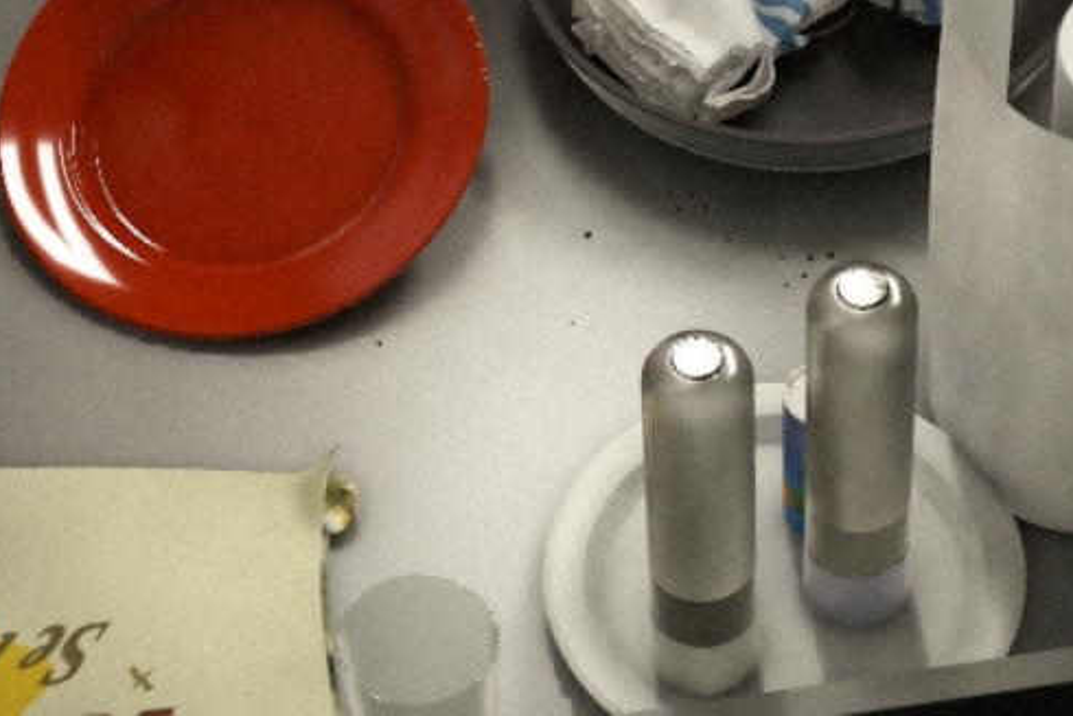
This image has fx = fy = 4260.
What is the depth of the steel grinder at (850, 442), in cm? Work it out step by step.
Real span: about 4.9 cm
Edges: (806, 442), (912, 444)
Span in pixels = sqrt((912 - 806)^2 + (444 - 442)^2) = 106 px
Depth = focal length * real span / span in pixels = 4260 * 4.9 / 106 = 196.9 cm
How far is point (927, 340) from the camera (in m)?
2.146
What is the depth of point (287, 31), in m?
2.244
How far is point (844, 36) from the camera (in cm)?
227.8
